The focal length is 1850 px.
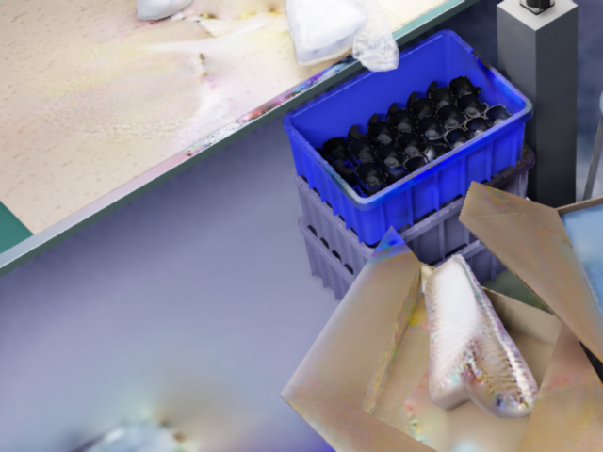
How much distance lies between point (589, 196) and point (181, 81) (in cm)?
119.6

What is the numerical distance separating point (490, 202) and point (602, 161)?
860 mm

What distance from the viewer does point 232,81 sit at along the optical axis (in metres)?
4.454

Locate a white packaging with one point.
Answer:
(463, 377)

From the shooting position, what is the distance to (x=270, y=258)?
5.045 meters

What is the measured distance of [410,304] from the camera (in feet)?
14.437

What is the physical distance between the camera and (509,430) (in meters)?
4.135

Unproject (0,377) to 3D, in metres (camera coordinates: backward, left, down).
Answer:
(-4.831, 0.786, 0.395)

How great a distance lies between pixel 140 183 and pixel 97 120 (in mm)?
255

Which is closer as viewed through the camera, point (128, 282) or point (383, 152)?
point (383, 152)

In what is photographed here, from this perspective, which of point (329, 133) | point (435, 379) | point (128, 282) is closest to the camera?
point (435, 379)

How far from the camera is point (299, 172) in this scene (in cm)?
471.0

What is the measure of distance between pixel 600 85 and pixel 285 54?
4.226ft

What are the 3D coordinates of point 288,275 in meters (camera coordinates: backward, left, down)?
(-4.993, 0.034, 0.133)

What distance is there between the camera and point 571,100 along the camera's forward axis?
4736 millimetres

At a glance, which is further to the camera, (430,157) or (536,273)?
(430,157)

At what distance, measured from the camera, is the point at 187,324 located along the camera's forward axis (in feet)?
16.080

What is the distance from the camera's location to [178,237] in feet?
16.850

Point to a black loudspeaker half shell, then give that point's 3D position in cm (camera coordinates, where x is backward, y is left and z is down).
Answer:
(477, 107), at (-468.5, -44.4, -29.8)
